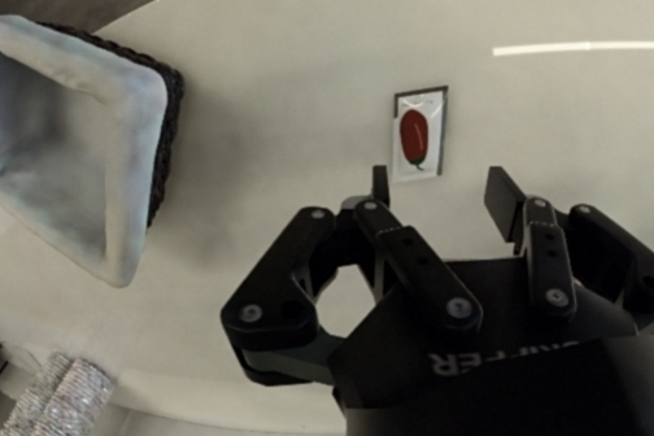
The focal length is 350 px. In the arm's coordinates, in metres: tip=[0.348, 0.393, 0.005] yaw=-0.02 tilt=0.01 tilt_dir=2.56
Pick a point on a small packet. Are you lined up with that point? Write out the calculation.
Small packet: pixel (415, 109)
Spot straight below the gripper: (421, 142)
Offset right in the image ≈ -0.005 m
Offset up in the image ≈ 0.022 m
Image right, in the arm's axes = (cos(yaw), sin(yaw)) = (cos(-0.02), sin(-0.02)) = (1.000, -0.020)
Image up, in the arm's axes = (-sin(yaw), cos(yaw)) = (0.020, 1.000)
Move = offset right × image right + offset up × image up = -0.005 × (1.000, -0.020) + 0.022 × (0.020, 1.000) = (-0.005, 0.022) m
New position = tip + move = (0.348, 0.393) + (-0.005, 0.022) = (0.343, 0.415) m
Distance to move = √((-0.005)² + 0.022²) = 0.023 m
Lined up (within 0.02 m)? 0.023 ≥ 0.02, so no
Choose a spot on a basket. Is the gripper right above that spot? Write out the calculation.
Basket: pixel (79, 160)
Spot straight below the gripper: (421, 142)
Offset right in the image ≈ -0.283 m
Offset up in the image ≈ -0.008 m
Image right, in the arm's axes = (cos(yaw), sin(yaw)) = (cos(-0.02), sin(-0.02)) = (1.000, -0.020)
Image up, in the arm's axes = (-sin(yaw), cos(yaw)) = (0.020, 1.000)
Move = offset right × image right + offset up × image up = -0.283 × (1.000, -0.020) + (-0.008) × (0.020, 1.000) = (-0.283, -0.002) m
New position = tip + move = (0.348, 0.393) + (-0.283, -0.002) = (0.065, 0.391) m
Distance to move = √((-0.283)² + (-0.002)²) = 0.283 m
Lined up (within 0.02 m)? 0.283 ≥ 0.02, so no
